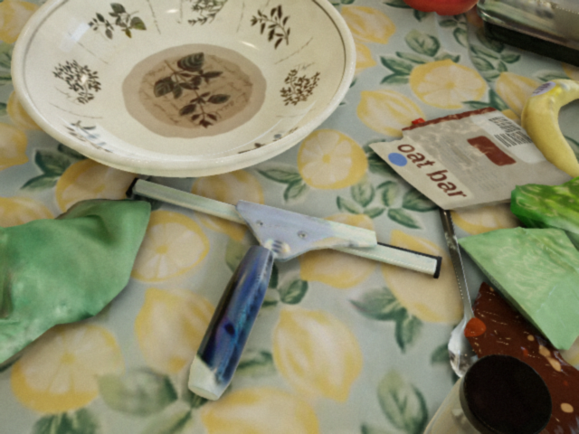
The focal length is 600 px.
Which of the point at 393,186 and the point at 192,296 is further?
the point at 393,186

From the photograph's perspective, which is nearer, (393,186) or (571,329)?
(571,329)

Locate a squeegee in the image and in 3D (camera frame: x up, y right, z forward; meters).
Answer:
(232, 309), at (-0.069, -0.043, 0.446)

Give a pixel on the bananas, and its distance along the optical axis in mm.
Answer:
[545, 105], 615 mm

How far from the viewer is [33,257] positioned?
463mm

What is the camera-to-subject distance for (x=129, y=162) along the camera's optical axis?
48.6 centimetres

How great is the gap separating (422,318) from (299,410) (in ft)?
0.420

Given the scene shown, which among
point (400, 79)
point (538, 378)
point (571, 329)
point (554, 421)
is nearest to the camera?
point (538, 378)

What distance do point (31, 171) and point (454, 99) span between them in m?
0.448

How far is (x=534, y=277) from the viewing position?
19.22 inches

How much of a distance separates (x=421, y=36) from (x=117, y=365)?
0.525 m

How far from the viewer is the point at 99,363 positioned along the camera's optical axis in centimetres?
45.3

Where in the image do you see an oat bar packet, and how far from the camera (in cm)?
[479, 149], 59.6 cm

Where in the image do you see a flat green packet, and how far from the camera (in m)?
(524, 256), 0.507 m

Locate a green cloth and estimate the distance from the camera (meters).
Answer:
(42,259), 0.462 meters

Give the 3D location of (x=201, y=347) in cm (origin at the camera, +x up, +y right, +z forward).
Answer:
(-9.5, -6.4, 43.3)

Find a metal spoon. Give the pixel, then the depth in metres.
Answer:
(463, 347), 0.472 metres

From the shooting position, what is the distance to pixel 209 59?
2.201 feet

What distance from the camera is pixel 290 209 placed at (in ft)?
1.819

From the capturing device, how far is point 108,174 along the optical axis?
57.0 cm

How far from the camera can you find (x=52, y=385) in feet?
1.445

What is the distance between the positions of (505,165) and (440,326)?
192 millimetres

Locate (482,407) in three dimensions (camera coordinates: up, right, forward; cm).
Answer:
(-10.7, 10.8, 33.5)
